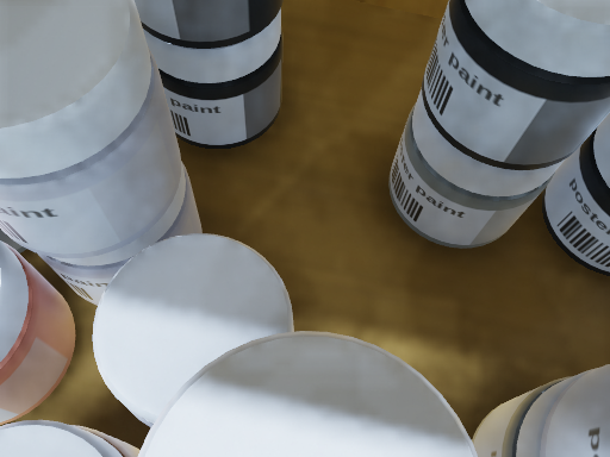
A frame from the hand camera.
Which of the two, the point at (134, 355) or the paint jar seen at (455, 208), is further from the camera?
The paint jar seen at (455, 208) is the farther one.
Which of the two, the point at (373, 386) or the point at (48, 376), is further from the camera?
The point at (48, 376) is the farther one.
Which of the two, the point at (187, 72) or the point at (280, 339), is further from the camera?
The point at (187, 72) is the farther one.
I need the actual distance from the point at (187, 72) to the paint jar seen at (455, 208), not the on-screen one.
Best guess: 9.2 centimetres.
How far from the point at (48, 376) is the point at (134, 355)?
Close to 5.2 centimetres.
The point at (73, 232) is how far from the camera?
Approximately 12.4 centimetres.
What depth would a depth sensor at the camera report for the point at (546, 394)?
Somewhere near 13.9 centimetres.
